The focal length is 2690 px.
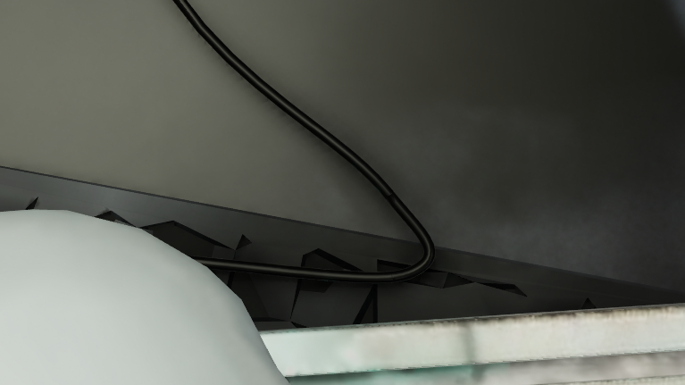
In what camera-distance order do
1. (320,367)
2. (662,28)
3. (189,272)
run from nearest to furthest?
(189,272), (320,367), (662,28)

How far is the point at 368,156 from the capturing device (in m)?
0.977

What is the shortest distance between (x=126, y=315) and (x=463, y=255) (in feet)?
1.429

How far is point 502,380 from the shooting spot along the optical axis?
0.935 m

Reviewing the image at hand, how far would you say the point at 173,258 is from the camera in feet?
1.847

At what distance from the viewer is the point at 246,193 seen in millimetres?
975

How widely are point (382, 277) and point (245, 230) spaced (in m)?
0.052

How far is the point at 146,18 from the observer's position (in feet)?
3.206

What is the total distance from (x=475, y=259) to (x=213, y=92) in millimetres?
113

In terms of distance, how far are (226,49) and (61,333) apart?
449mm

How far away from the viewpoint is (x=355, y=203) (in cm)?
97.6

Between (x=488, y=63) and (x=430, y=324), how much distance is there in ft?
0.362

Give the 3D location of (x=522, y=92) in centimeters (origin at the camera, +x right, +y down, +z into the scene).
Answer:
(6.6, -3.6, 97.9)

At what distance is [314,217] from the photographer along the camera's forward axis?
976 millimetres

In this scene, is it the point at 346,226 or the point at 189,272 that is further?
the point at 346,226

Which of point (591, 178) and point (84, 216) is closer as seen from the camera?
point (84, 216)

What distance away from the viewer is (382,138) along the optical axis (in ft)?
3.207

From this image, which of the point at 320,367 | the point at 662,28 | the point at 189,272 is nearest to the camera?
the point at 189,272

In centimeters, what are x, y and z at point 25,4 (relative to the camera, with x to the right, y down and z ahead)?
(-11.5, -6.8, 97.6)

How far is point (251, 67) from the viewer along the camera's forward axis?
97.7cm

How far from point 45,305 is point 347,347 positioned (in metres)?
0.395

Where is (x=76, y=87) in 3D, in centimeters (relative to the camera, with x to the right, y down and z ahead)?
(-9.6, -3.8, 97.6)

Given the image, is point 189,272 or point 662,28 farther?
point 662,28
